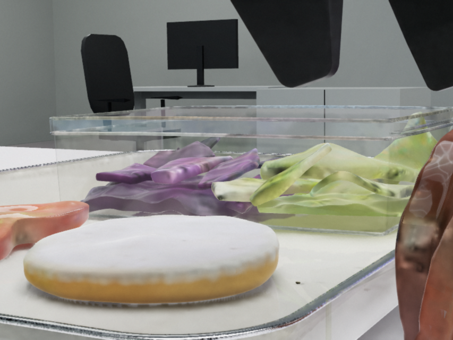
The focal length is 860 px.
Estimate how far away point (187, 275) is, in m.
0.28
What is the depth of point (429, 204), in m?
0.17
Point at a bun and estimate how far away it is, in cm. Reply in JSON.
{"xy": [156, 247], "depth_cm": 29.8}
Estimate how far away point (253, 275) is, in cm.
28.7
